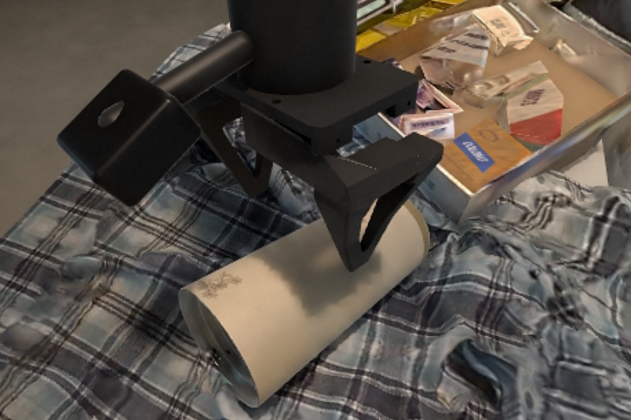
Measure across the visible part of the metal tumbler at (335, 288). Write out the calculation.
Real size ~ 17.2 cm
Endpoints: (216, 349), (429, 242)
Size in pixels = sqrt((429 - 216)**2 + (349 - 242)**2) = 238 px
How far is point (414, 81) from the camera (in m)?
0.203
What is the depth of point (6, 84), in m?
1.730
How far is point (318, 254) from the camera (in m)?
0.293
